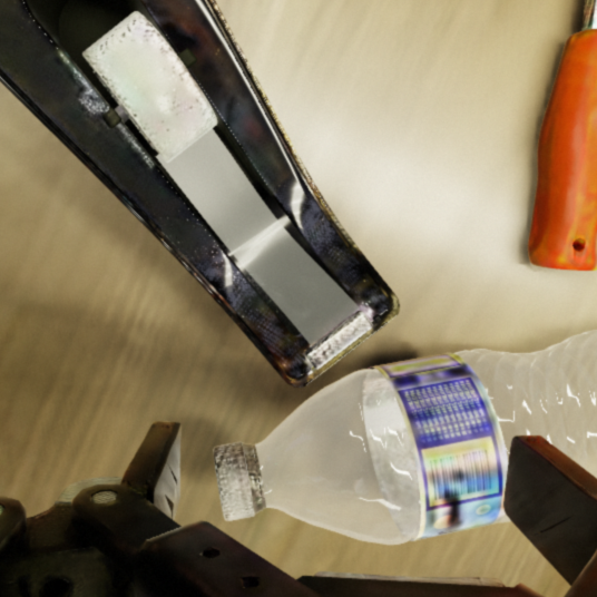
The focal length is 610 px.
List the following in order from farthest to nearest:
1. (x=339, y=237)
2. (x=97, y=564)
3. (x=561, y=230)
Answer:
(x=561, y=230), (x=339, y=237), (x=97, y=564)

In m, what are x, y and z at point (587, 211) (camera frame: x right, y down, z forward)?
(0.111, -0.034, 0.247)

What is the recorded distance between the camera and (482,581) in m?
0.098

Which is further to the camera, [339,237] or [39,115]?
[339,237]

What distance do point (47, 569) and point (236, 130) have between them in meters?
0.137

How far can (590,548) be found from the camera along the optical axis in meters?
0.126

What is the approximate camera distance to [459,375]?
0.731 ft

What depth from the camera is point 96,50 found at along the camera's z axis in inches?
6.73

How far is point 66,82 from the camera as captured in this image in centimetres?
17.2

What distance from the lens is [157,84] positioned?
16.9 cm

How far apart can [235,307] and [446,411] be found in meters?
0.080

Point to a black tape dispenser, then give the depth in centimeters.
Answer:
(198, 140), 18.9 centimeters

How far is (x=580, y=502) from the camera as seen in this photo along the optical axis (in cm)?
13.0

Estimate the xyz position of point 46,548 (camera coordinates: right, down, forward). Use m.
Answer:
(-0.043, 0.042, 0.101)

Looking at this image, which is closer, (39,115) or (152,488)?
(152,488)

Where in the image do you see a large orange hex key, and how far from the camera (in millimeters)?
(577,235), 248 millimeters

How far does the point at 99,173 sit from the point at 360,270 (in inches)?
3.38

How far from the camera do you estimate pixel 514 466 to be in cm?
15.7

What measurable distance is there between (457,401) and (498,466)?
0.025 m
